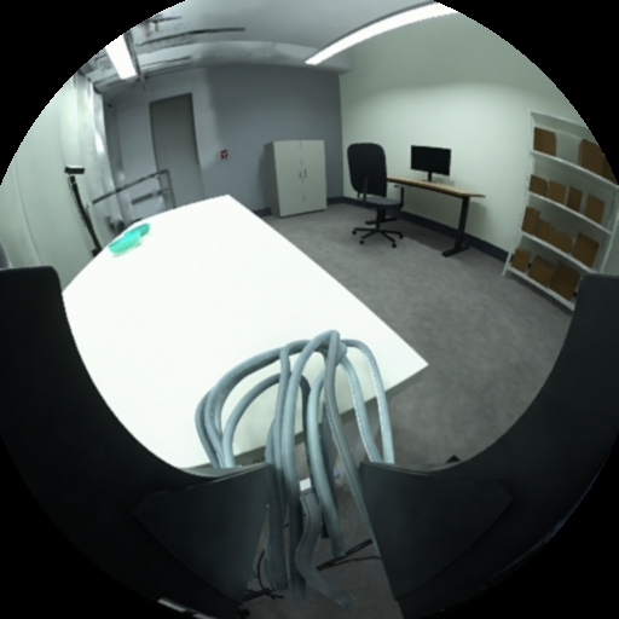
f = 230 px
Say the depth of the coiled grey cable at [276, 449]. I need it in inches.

Roughly 4.0 inches.

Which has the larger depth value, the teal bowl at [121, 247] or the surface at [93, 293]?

The teal bowl at [121, 247].

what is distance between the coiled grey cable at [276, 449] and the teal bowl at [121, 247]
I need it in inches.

Roughly 35.3 inches.

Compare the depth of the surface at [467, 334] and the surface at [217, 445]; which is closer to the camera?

The surface at [217, 445].

